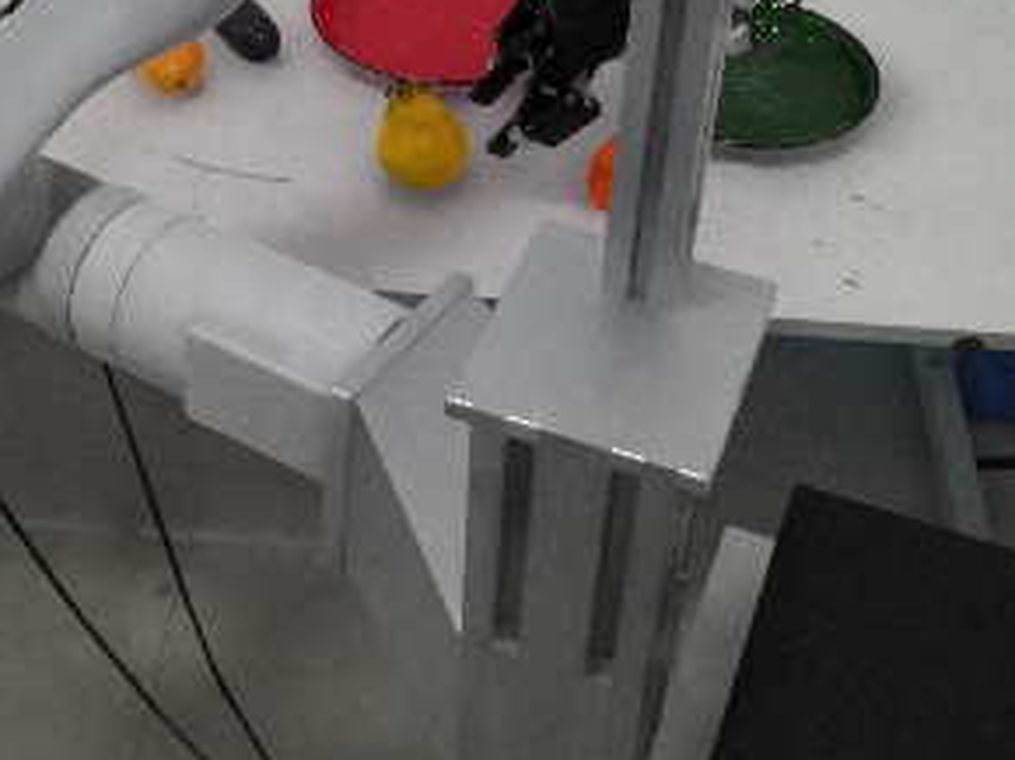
The distance from the camera to the yellow pear at (418,141) comes out to 4 ft.
